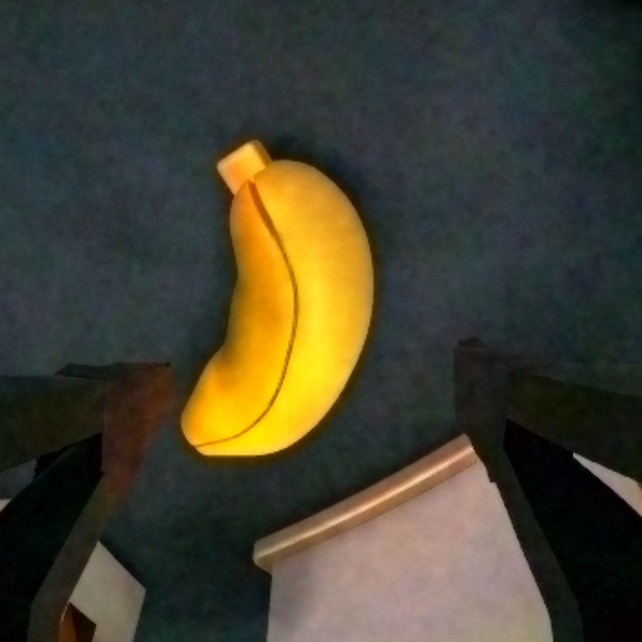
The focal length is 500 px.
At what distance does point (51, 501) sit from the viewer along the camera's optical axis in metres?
0.073

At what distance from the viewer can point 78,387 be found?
0.238 ft

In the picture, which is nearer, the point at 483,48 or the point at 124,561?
the point at 483,48

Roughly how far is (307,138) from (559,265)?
0.284 feet

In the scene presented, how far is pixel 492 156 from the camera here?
0.127 m

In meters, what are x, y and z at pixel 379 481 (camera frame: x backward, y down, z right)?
(-0.180, 0.060, 0.022)

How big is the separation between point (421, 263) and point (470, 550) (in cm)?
8.9

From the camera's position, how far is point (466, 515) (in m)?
0.150

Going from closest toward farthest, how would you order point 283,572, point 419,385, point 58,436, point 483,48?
1. point 58,436
2. point 483,48
3. point 419,385
4. point 283,572

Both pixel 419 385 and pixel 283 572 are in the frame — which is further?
pixel 283 572

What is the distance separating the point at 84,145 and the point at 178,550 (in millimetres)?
176

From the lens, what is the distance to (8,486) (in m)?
0.196

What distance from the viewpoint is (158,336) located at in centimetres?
15.4

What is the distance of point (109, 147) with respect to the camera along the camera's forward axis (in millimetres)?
126

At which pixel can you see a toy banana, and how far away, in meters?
(294,225), 0.104 meters

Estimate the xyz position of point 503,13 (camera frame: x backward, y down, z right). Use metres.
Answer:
(-0.108, -0.080, 0.050)

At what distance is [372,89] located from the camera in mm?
119

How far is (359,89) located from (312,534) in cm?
15.7
